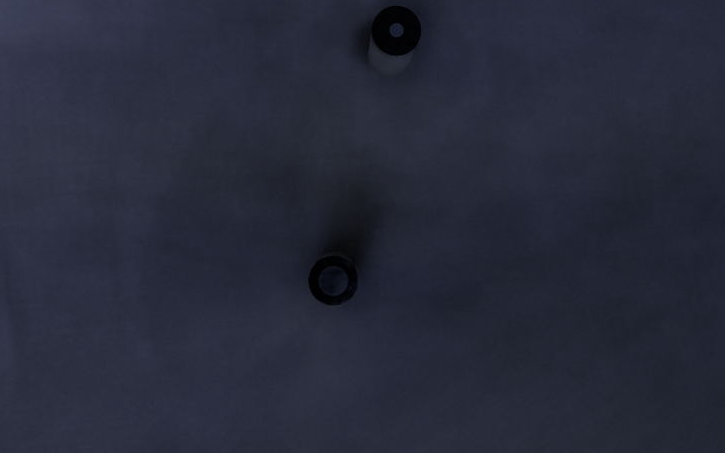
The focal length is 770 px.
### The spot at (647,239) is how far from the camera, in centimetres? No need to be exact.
14cm.

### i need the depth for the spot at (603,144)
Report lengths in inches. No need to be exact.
5in.

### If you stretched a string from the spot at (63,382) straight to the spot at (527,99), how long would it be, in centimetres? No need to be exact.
10cm.

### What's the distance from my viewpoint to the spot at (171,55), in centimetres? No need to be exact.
14cm.

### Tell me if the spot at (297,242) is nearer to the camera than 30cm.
Yes.

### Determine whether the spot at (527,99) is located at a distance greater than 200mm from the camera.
No.

